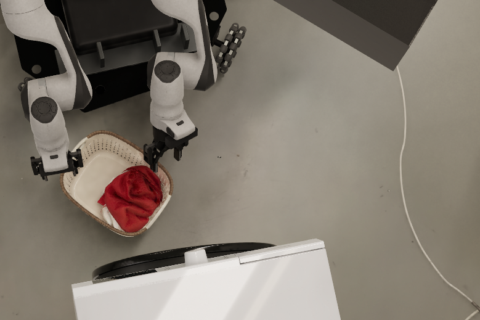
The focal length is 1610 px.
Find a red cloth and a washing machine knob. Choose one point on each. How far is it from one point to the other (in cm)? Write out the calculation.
Red cloth: at (131, 185), depth: about 450.8 cm
Washing machine knob: at (195, 259), depth: about 373.4 cm
Gap in the image plane: about 25.5 cm
Depth gap = 450.8 - 373.4 = 77.4 cm
Total distance = sqrt(gap in the image plane^2 + depth gap^2) = sqrt(25.5^2 + 77.4^2) = 81.5 cm
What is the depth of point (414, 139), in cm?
465.8
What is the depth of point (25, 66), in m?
4.484
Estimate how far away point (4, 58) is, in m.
4.651
